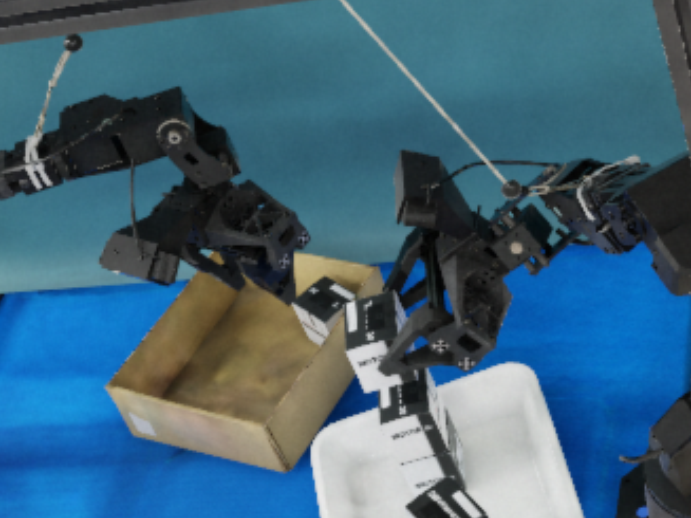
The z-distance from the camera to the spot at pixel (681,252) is 92 centimetres.
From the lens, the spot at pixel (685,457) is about 119 centimetres away.
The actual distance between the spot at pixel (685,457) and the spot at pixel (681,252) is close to 32 centimetres.
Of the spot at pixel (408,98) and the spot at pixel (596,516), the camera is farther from the spot at pixel (408,98).
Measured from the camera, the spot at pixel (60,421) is 171 centimetres away.
